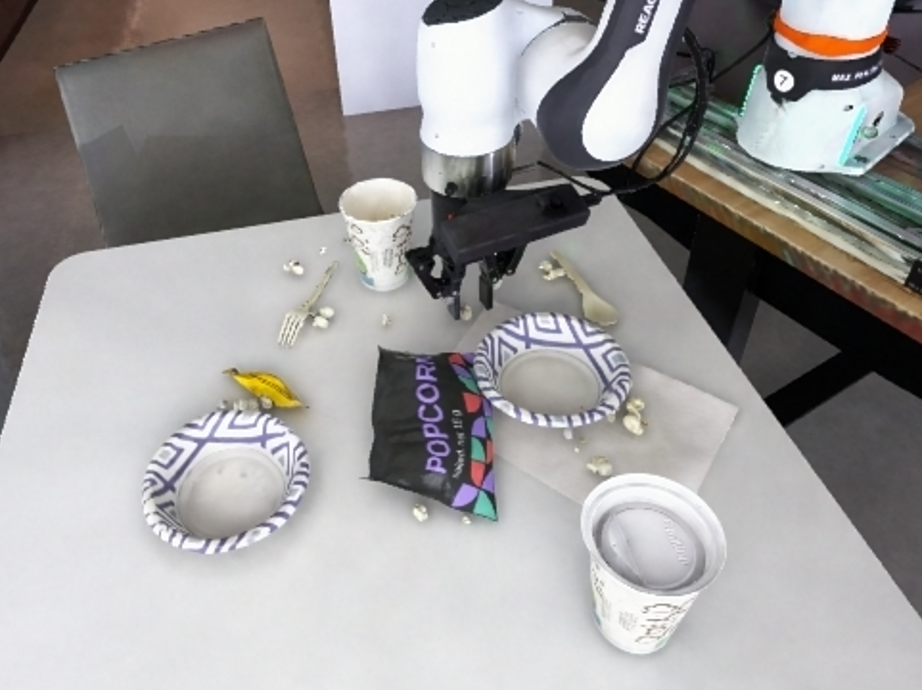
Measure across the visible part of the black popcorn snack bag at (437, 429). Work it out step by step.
True span: about 11.3 cm
Edges: (372, 420), (492, 438)
Span in the image = sqrt((492 - 372)^2 + (438 - 420)^2) = 121 px
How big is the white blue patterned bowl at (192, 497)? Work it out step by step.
True span: about 14.4 cm
Edges: (166, 540), (283, 423)
Span in the image = sqrt((283 - 166)^2 + (540 - 423)^2) = 165 px
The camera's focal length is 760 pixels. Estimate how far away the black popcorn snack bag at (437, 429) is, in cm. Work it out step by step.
Distance from the camera = focal length * true span / span in the image = 760 * 11.3 / 121 = 71.0 cm
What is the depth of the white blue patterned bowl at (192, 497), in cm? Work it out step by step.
Distance from the camera = focal length * true span / span in the image = 760 * 14.4 / 165 = 66.3 cm
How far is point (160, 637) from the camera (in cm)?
61.3
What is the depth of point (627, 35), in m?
0.567
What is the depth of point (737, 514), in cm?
65.2
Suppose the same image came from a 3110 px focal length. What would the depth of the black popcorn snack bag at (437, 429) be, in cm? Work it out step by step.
Distance from the camera = focal length * true span / span in the image = 3110 * 11.3 / 121 = 290.4 cm
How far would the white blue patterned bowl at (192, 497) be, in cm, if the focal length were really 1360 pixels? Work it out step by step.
Distance from the camera = focal length * true span / span in the image = 1360 * 14.4 / 165 = 118.7 cm
